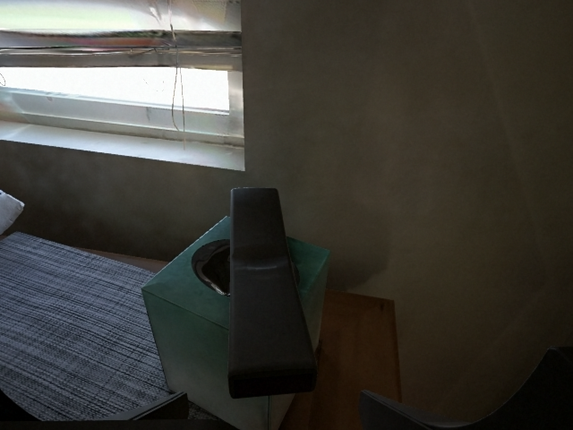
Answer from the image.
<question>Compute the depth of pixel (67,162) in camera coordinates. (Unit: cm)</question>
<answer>I'd say 51.5cm.</answer>
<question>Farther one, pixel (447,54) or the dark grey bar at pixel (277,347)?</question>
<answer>Pixel (447,54) is further away.</answer>
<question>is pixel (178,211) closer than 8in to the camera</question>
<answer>no</answer>
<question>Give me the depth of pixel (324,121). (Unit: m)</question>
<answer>Looks like 0.405m.</answer>
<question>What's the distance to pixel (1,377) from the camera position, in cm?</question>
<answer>Approximately 32.3cm.</answer>
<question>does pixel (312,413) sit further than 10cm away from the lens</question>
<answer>yes</answer>
